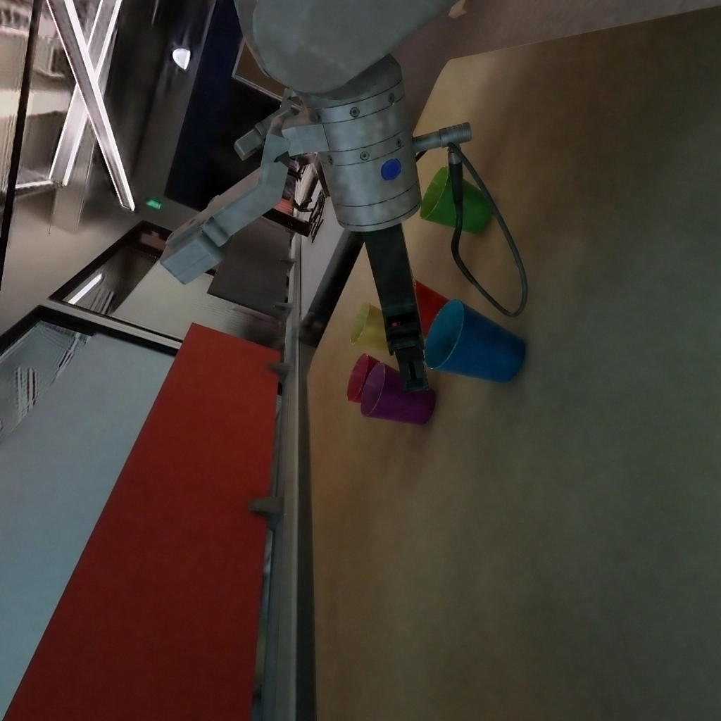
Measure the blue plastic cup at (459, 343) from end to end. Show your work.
True size ≈ 10.1 cm
Edges: (430, 326), (514, 376)
Apparent size = sqrt((514 - 430)^2 + (376 - 326)^2) = 98 px
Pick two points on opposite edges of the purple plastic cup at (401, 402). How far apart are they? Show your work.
True size ≈ 10.1 cm
Edges: (364, 385), (430, 417)
Apparent size = sqrt((430 - 364)^2 + (417 - 385)^2) = 73 px
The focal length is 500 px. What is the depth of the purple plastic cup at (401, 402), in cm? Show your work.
Distance from the camera = focal length * true size / apparent size = 500 * 10.1 / 73 = 69.2 cm
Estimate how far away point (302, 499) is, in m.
1.063
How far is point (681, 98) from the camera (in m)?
0.411
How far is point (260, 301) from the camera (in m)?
1.999
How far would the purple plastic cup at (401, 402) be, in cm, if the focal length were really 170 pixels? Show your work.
Distance from the camera = focal length * true size / apparent size = 170 * 10.1 / 73 = 23.5 cm
